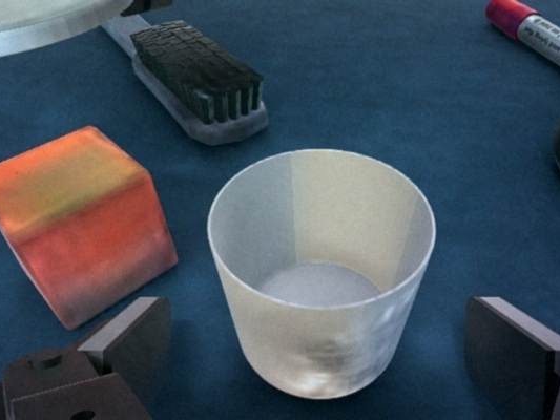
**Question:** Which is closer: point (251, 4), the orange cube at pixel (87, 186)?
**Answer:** The orange cube at pixel (87, 186).

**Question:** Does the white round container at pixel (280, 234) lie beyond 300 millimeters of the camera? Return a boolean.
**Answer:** False

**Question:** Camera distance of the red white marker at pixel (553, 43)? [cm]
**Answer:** Approximately 24.8 centimeters.

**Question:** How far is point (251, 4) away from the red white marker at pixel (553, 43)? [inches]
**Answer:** Approximately 8.5 inches.

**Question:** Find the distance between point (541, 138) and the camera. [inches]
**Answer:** Approximately 8.0 inches.

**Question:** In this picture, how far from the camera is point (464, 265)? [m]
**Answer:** Approximately 0.151 meters.

